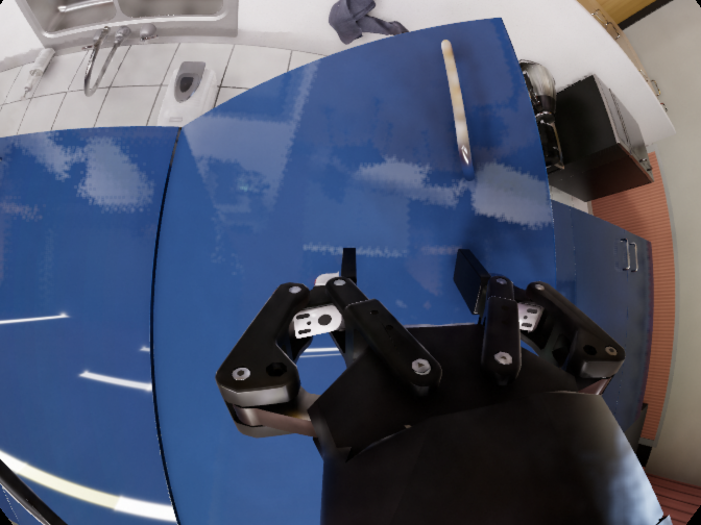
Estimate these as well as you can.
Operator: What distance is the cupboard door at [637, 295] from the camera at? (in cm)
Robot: 76.2 centimeters
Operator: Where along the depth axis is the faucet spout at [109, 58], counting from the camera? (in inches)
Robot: 21.5 inches
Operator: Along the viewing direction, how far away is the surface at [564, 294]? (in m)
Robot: 0.575 meters
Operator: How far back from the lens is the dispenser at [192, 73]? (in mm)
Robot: 608 millimeters
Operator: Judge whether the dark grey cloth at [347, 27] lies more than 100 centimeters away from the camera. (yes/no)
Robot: No
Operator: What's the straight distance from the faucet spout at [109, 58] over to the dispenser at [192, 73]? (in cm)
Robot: 35.5 centimeters
